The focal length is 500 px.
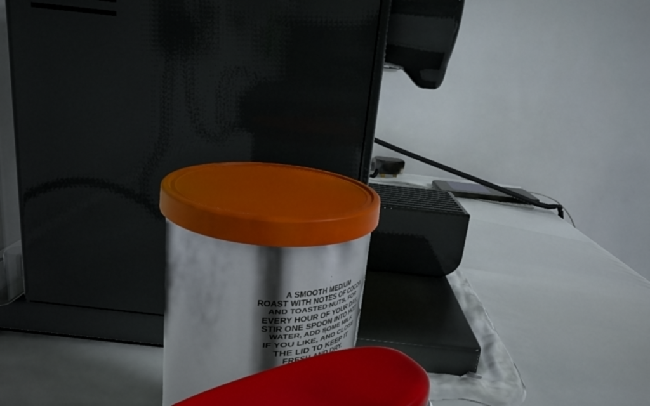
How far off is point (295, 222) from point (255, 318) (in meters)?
0.03

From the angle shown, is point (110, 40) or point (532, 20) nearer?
point (110, 40)

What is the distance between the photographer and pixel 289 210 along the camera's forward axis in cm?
15.4

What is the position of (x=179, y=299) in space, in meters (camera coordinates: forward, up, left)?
(0.162, -0.031, 0.047)

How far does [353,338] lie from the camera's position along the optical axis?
0.18 meters

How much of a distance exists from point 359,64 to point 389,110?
58.4cm

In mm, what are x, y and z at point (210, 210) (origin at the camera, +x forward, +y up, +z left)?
(145, -2, 33)

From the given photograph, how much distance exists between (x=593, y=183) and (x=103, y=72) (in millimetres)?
814

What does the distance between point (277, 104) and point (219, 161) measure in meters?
0.04

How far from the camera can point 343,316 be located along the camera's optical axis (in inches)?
6.60

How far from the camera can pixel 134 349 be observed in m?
0.30

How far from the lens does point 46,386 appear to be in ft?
0.85

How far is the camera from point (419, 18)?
263mm

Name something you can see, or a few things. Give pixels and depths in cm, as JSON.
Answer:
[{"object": "orange lid", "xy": [245, 212], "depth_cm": 14.8}]

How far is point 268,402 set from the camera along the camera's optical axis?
69mm

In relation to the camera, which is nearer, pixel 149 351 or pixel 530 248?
pixel 149 351

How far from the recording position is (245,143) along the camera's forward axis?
10.44 inches

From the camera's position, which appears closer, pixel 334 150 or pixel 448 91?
pixel 334 150
